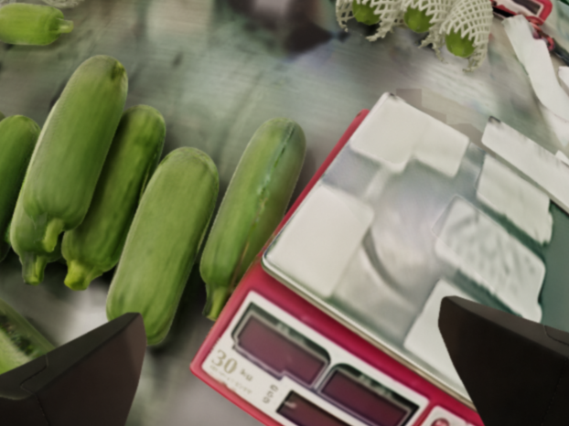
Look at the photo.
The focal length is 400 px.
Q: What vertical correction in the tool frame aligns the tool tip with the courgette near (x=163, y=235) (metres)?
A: Down: 0.039 m.
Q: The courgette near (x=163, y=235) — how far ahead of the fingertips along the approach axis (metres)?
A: Around 0.212 m.
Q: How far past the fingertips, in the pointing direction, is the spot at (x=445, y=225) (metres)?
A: Around 0.179 m.
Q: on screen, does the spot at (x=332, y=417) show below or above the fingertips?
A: Below.
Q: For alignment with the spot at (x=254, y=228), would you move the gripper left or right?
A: Left.
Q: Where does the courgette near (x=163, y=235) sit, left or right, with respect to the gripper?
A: Left.
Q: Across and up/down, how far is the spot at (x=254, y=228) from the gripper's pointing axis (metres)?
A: Left: 0.016 m, down: 0.040 m.
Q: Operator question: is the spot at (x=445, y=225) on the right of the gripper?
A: Yes.
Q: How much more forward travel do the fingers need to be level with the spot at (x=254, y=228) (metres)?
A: Around 0.231 m.
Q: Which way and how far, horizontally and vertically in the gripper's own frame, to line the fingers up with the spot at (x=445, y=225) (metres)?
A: Right: 0.133 m, down: 0.023 m.
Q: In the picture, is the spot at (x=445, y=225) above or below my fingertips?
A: Above.
